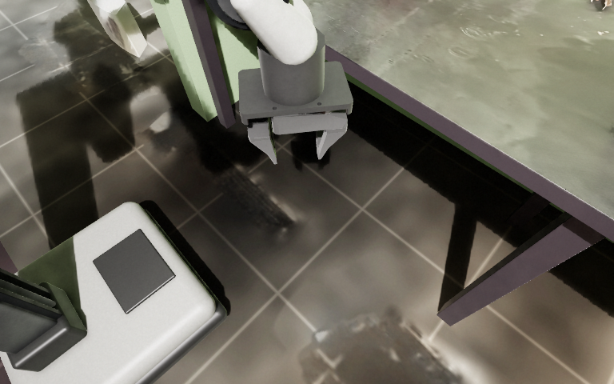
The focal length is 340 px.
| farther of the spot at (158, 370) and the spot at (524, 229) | the spot at (524, 229) |
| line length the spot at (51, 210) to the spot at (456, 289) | 1466 millimetres |
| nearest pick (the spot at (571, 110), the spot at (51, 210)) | the spot at (571, 110) |
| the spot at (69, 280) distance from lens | 936 millimetres |
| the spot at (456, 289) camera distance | 1107 millimetres |
